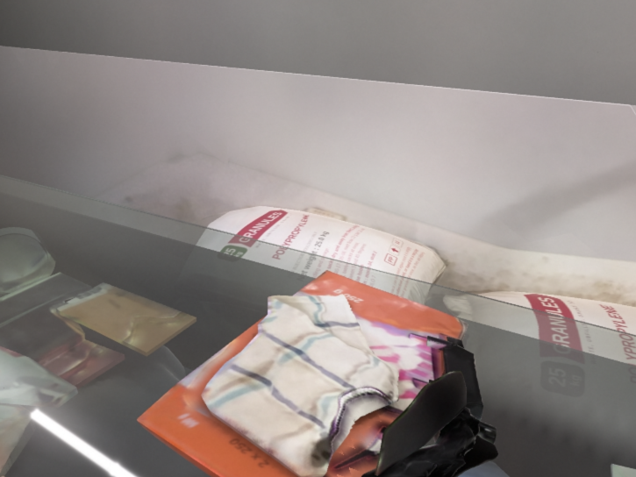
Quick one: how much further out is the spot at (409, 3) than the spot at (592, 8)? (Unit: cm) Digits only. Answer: 16.3
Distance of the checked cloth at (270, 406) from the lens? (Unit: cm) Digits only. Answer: 37.2
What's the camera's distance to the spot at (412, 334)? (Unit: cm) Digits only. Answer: 50.9
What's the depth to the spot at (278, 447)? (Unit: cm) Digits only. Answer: 33.8
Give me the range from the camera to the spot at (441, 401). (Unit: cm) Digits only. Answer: 33.8
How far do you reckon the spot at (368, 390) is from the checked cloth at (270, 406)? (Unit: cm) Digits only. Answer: 9.6
